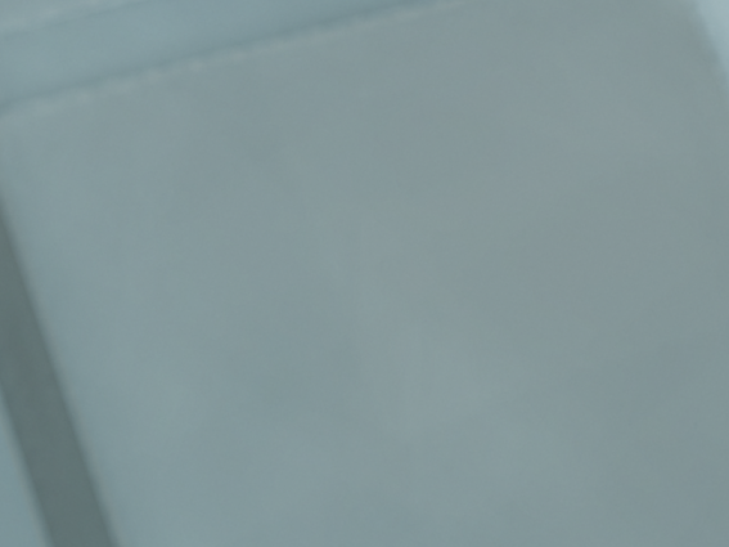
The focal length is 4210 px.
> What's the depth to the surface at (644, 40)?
Roughly 1076mm.
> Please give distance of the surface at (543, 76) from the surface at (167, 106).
Roughly 96mm.
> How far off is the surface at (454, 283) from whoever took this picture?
Roughly 1044mm.
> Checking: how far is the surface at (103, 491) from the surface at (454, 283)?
Roughly 103mm.
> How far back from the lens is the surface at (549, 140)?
Roughly 1062mm.
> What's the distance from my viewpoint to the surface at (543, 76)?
Roughly 1069mm.
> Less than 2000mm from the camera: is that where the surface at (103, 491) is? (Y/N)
Y.
